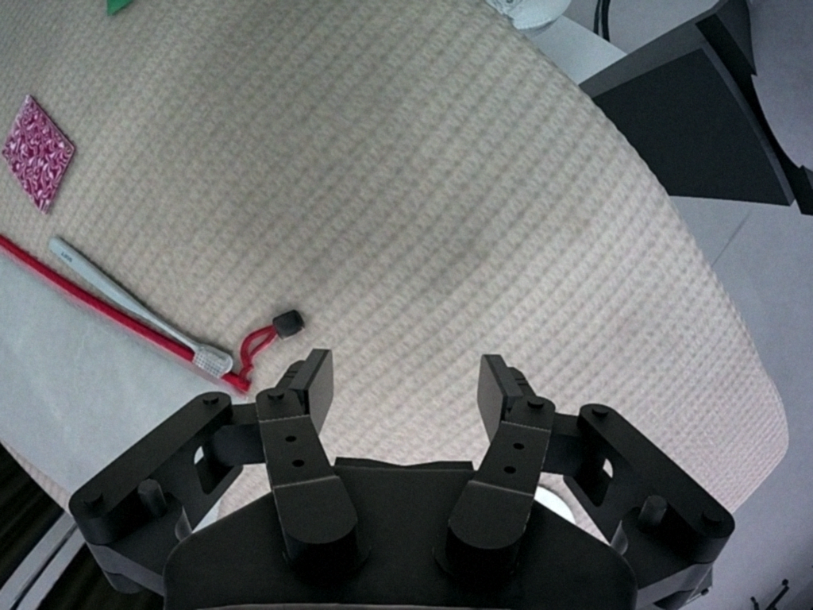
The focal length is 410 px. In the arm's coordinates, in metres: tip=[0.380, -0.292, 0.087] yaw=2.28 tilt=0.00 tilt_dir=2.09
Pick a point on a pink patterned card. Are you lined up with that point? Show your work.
Pink patterned card: at (43, 171)
Where the gripper would land: (407, 315)
Offset right in the image ≈ -0.268 m
Offset up in the image ≈ 0.101 m
Image right, in the arm's axes = (cos(yaw), sin(yaw)) = (cos(2.28), sin(2.28)) = (-0.651, 0.759)
Image up, in the arm's axes = (-sin(yaw), cos(yaw)) = (-0.759, -0.651)
Move = offset right * image right + offset up * image up = -0.268 * (-0.651, 0.759) + 0.101 * (-0.759, -0.651) = (0.098, -0.269) m
New position = tip + move = (0.380, -0.292) + (0.098, -0.269) = (0.478, -0.561) m
Length of the move = sqrt(0.098^2 + (-0.269)^2) = 0.286 m
Lined up (within 0.02 m)? 0.286 >= 0.02, so no
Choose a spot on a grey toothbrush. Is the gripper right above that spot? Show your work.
Grey toothbrush: at (223, 365)
Where the gripper would land: (407, 315)
Offset right in the image ≈ -0.108 m
Offset up in the image ≈ -0.030 m
Image right, in the arm's axes = (cos(yaw), sin(yaw)) = (cos(2.28), sin(2.28)) = (-0.651, 0.759)
Image up, in the arm's axes = (-sin(yaw), cos(yaw)) = (-0.759, -0.651)
Move = offset right * image right + offset up * image up = -0.108 * (-0.651, 0.759) + (-0.030) * (-0.759, -0.651) = (0.093, -0.062) m
New position = tip + move = (0.380, -0.292) + (0.093, -0.062) = (0.473, -0.354) m
Length of the move = sqrt(0.093^2 + (-0.062)^2) = 0.112 m
Lined up (within 0.02 m)? 0.112 >= 0.02, so no
